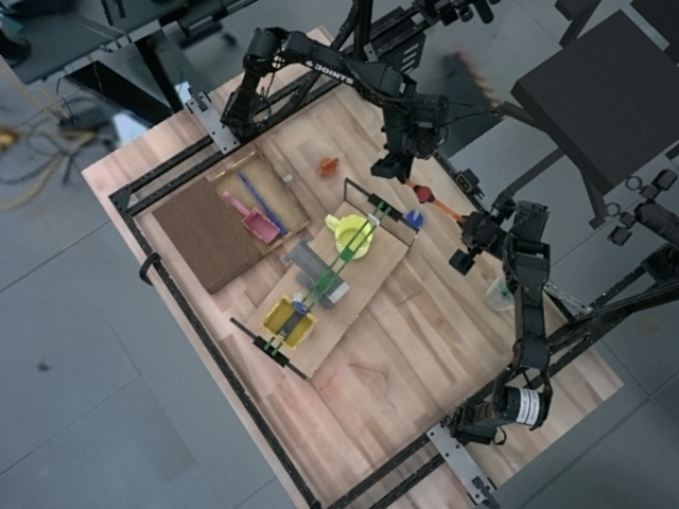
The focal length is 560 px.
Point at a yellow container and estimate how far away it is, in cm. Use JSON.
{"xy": [293, 339], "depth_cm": 112.6}
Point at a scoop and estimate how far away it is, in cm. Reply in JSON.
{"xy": [258, 220], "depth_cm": 140.4}
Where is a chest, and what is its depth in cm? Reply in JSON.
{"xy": [201, 214], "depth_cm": 135.4}
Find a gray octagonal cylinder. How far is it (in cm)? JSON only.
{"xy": [306, 259], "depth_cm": 122.2}
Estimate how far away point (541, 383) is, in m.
1.296
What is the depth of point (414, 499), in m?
1.250
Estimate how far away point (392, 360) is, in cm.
132.8
